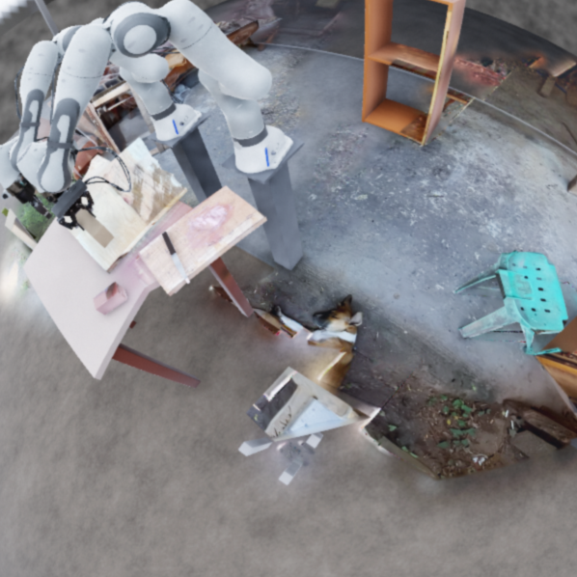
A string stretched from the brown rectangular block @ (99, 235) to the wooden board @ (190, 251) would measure 0.3 meters.
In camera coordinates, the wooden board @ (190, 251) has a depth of 0.9 meters.
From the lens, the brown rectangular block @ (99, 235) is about 0.8 meters away.
